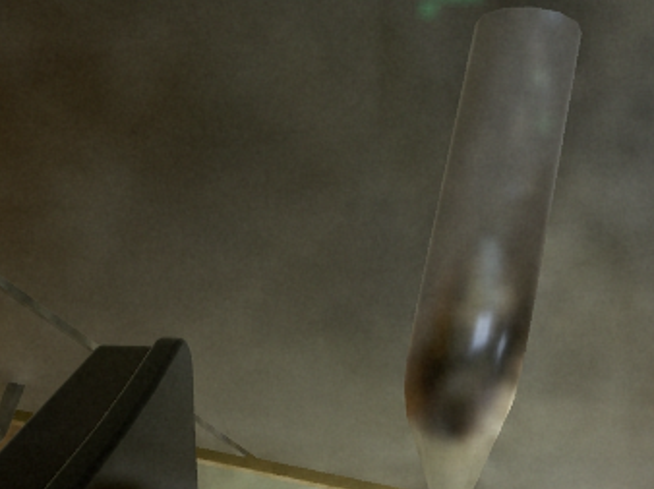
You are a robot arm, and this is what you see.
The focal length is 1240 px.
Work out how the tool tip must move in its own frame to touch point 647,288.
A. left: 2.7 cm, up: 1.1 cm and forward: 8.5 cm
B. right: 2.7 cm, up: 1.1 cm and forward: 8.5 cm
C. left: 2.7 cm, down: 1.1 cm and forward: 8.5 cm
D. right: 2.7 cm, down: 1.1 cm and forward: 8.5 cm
D.
